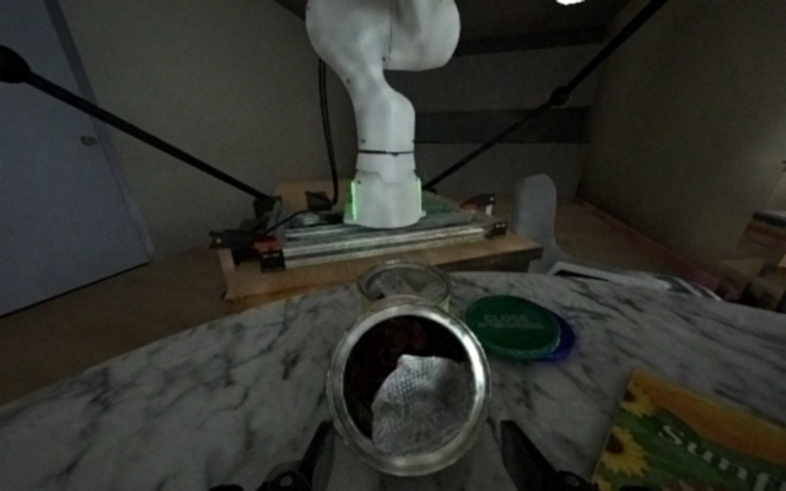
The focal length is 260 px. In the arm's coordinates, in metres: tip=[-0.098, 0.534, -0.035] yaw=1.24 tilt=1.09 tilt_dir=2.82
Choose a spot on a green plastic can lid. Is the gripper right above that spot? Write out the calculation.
Green plastic can lid: at (511, 325)
Going straight down, the gripper lands at: (414, 441)
Error right in the picture ≈ 0.103 m
Error up in the picture ≈ 0.108 m
Picture right, in the arm's axes = (cos(yaw), sin(yaw)) = (cos(1.24), sin(1.24)) = (0.325, 0.946)
Picture up, in the arm's axes = (-sin(yaw), cos(yaw)) = (-0.946, 0.325)
Move = error right × picture right + error up × picture up = 0.103 × (0.325, 0.946) + 0.108 × (-0.946, 0.325) = (-0.069, 0.133) m
Target = tip + move = (-0.098, 0.534) + (-0.069, 0.133) = (-0.167, 0.667) m
Length of the move = √((-0.069)² + 0.133²) = 0.150 m
Lined up (within 0.02 m)? 0.150 ≥ 0.02, so no
